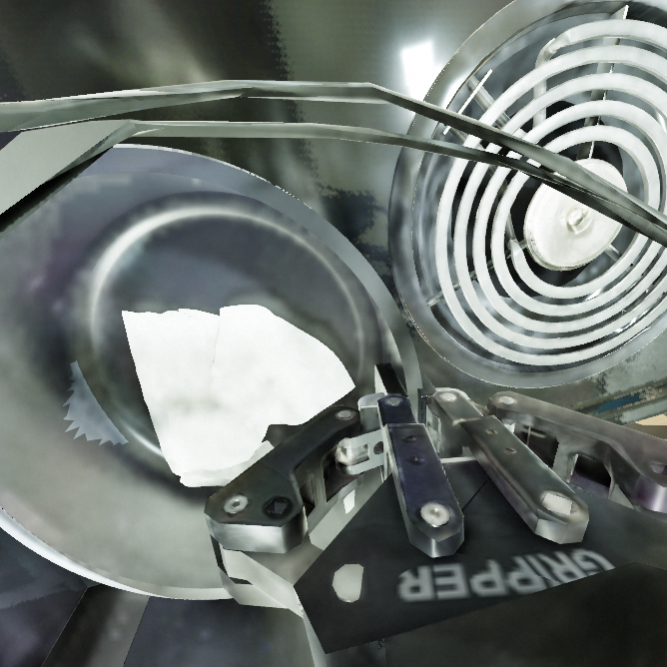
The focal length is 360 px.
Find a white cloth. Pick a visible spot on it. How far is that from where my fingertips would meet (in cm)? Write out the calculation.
Where the fingertips would meet: pixel (396, 382), depth ≈ 17.3 cm
White cloth: pixel (261, 385), depth ≈ 20.9 cm
Ahead = object depth − fingertip depth = 20.9 − 17.3 = 3.6 cm
Right of the fingertips ≈ -7.3 cm
Down from the fingertips ≈ 0.4 cm
Total distance = √(ahead² + right² + down²) = √(3.6² + (-7.3)² + 0.4²) = 8.1 cm
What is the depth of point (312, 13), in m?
0.177
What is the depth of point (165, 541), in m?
0.193
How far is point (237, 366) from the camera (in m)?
0.204
